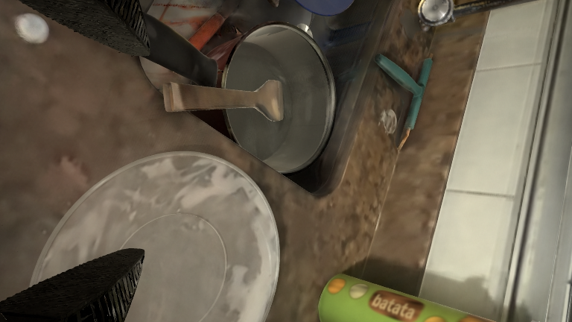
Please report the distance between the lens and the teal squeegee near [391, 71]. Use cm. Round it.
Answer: 55 centimeters.
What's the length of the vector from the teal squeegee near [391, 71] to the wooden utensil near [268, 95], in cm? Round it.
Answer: 19 centimeters.
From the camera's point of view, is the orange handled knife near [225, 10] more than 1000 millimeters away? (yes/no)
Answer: No.
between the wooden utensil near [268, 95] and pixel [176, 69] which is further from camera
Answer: The wooden utensil near [268, 95].
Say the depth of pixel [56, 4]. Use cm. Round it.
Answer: 13 centimeters.
